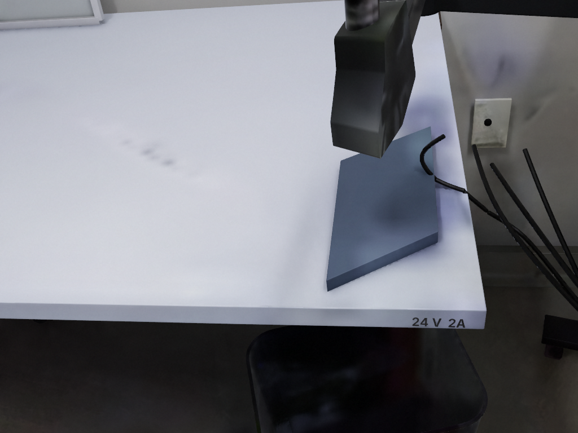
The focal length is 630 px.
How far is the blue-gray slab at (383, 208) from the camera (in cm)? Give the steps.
True size ≈ 10.8 cm
Edge pixels: (334, 212), (436, 204)
Apparent size = √((436 − 334)² + (212 − 204)²) = 102 px
Distance = focal length × true size / apparent size = 630 × 10.8 / 102 = 66.7 cm
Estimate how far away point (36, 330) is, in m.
1.64
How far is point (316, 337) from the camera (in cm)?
105.5
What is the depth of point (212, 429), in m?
1.36
